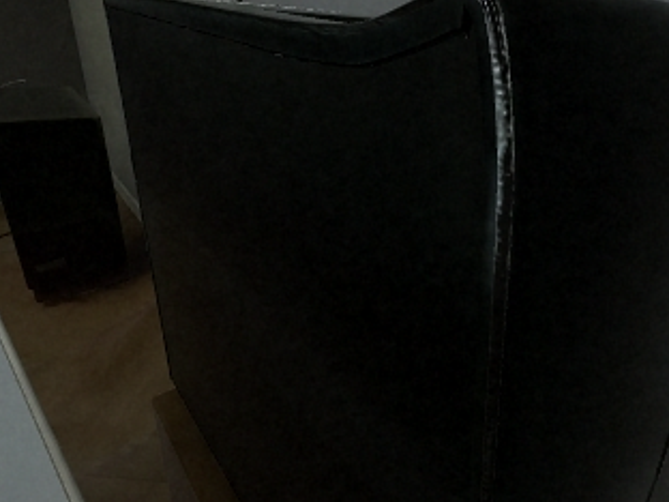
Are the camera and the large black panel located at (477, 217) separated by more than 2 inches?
yes
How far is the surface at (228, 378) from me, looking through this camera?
approximately 15.0 inches
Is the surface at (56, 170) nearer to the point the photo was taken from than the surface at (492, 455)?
no
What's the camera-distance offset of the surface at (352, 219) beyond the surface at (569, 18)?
approximately 2.6 inches
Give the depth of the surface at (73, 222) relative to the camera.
approximately 56.0 inches
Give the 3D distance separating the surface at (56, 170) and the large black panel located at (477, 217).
approximately 55.5 inches
